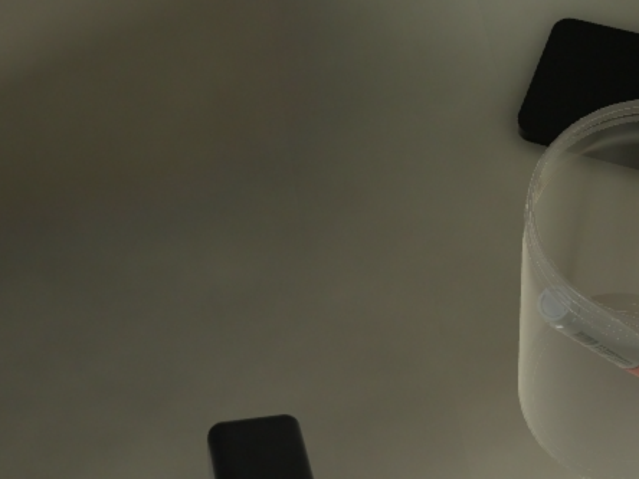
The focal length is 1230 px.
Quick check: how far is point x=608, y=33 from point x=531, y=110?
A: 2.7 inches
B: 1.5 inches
A
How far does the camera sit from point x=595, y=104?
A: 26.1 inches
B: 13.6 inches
A
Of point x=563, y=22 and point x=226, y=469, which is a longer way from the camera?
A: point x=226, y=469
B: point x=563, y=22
B
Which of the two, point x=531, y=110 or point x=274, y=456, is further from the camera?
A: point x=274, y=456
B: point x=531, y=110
B
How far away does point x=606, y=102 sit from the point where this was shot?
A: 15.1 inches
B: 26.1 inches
B
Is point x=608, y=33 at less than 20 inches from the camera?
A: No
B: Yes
A
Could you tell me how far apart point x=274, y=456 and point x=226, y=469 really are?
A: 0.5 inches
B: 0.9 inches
A
